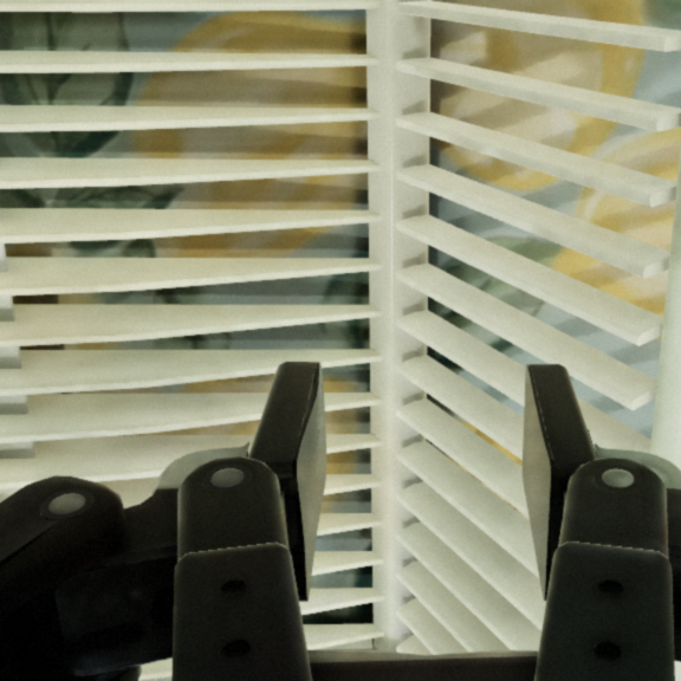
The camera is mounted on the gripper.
### How far is the white plastic container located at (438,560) from the end of the gripper fingers?
A. 65 centimetres B. 131 centimetres C. 32 centimetres D. 16 centimetres
D

### fingertips to point (387,136), forward component along the approach axis only?
A. 21 centimetres B. 14 centimetres C. 31 centimetres D. 46 centimetres
B

### How far is point (387,136) laterally from where the fingertips are? A rough figure will do.
Left: 1 centimetre.

### With respect to the gripper, is point (584,358) located on the left or on the right?
A. right B. left
A

### Compute the distance along the gripper's forward axis from the finger tips to point (45,305).
A. 25 centimetres B. 14 centimetres
B

### wrist camera vertical offset from the gripper's centerline to point (387,136)
A. up: 2 centimetres B. down: 2 centimetres
A

